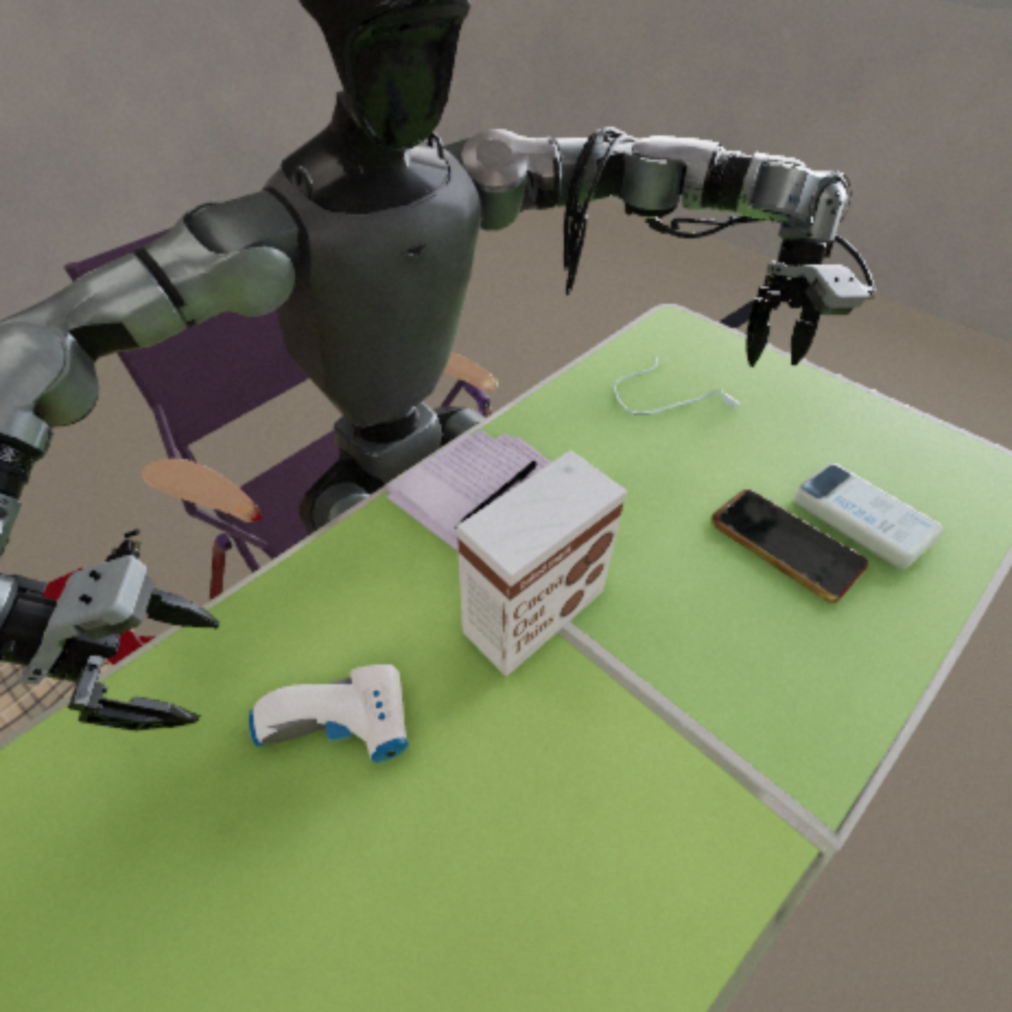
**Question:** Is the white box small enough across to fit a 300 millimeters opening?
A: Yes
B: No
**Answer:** A

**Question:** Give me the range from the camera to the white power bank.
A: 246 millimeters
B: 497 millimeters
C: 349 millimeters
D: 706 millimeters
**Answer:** D

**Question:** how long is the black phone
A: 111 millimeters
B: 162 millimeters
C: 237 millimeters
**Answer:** B

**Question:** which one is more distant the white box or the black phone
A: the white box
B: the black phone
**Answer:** B

